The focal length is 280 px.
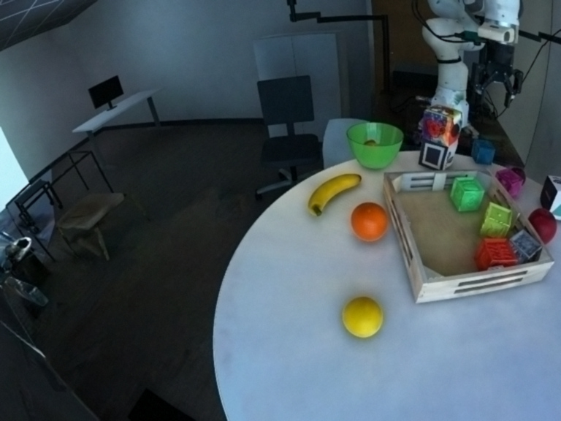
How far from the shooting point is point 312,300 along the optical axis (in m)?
0.439

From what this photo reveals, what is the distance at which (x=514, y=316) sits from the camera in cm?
32.8

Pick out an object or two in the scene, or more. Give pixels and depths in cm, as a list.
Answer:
- dark blue block (479, 153): 64.5 cm
- green bowl (356, 139): 75.2 cm
- yellow lemon (363, 315): 34.9 cm
- swivel chair (291, 102): 214.3 cm
- orange (372, 222): 47.4 cm
- wooden tray (445, 239): 48.0 cm

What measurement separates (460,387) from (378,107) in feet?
3.713

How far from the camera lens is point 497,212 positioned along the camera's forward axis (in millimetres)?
440

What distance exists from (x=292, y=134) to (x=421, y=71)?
4.102ft

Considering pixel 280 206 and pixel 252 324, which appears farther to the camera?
pixel 280 206

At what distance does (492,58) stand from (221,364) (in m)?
0.824

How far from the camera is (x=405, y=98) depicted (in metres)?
1.233

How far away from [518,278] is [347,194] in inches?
16.36

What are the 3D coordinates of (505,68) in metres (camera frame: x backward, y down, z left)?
(-0.463, -0.341, -0.541)

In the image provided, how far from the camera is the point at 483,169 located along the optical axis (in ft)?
1.810

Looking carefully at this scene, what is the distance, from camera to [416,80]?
1.347 metres

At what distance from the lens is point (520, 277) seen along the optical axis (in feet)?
1.152

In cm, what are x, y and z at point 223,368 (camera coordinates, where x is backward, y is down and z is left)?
(-36.4, 23.2, 8.3)

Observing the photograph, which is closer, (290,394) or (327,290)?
(290,394)

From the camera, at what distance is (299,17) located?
706 millimetres

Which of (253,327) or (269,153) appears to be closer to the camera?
(253,327)
